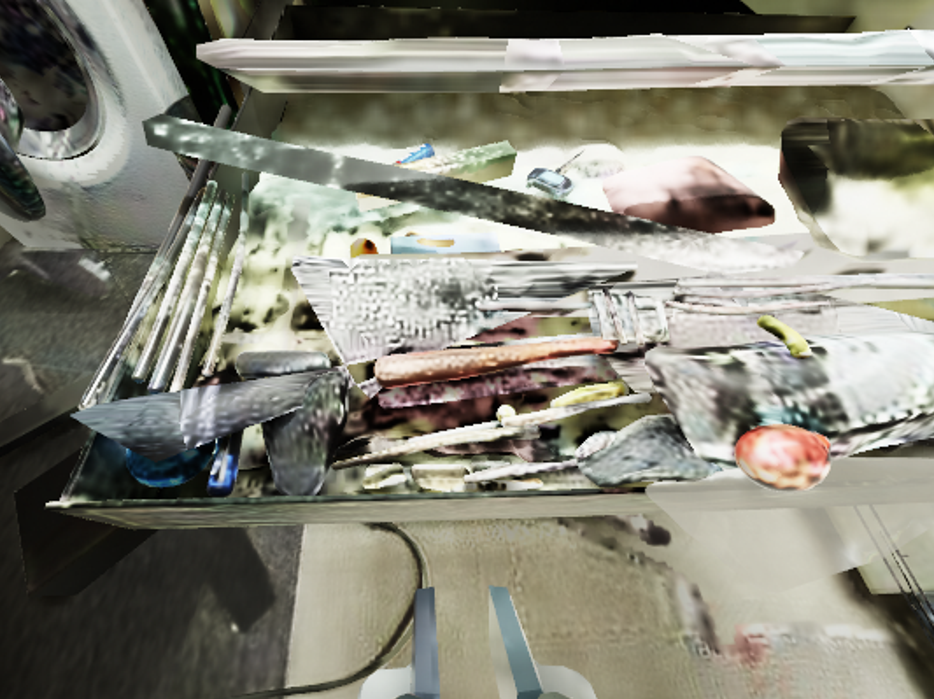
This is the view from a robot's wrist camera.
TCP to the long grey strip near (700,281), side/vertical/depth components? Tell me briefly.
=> Shift 116 mm right, 116 mm up and 60 mm forward.
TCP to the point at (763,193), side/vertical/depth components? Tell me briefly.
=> Shift 279 mm right, 209 mm up and 215 mm forward.
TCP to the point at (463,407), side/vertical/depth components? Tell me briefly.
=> Shift 10 mm right, 50 mm up and 91 mm forward.
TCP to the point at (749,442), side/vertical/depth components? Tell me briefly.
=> Shift 103 mm right, 53 mm up and 15 mm forward.
